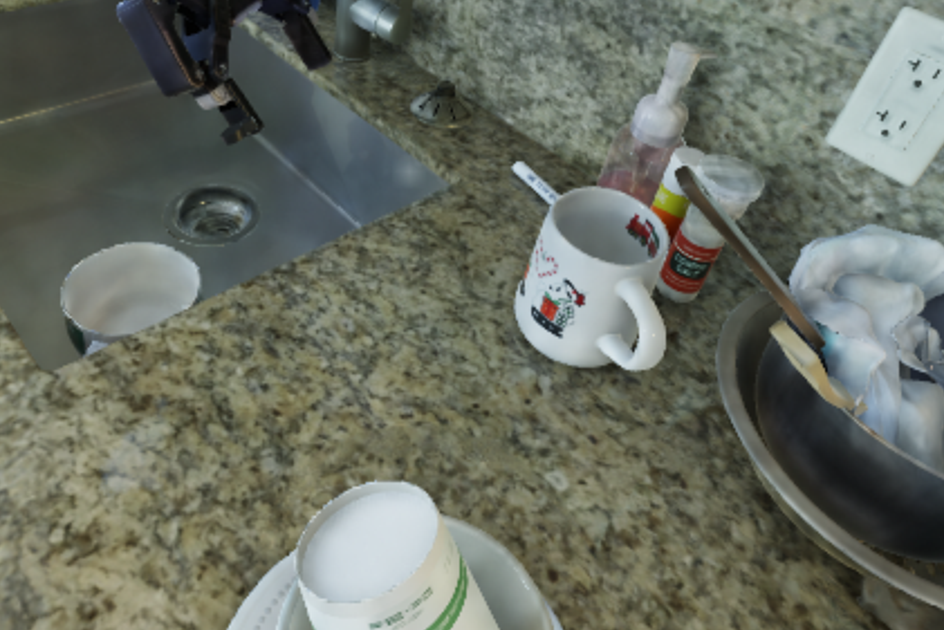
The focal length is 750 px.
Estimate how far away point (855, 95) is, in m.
0.55
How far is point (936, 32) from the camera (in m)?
0.49
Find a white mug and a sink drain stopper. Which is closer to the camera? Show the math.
White mug: pixel (566, 285), depth: about 52.4 cm
Sink drain stopper: pixel (431, 110), depth: about 79.9 cm
Comparison: 52.4 < 79.9
Closer to the camera: white mug
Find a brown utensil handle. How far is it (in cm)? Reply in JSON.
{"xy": [770, 283], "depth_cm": 42.5}
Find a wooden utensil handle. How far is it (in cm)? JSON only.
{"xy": [783, 330], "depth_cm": 34.0}
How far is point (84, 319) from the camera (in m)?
0.71
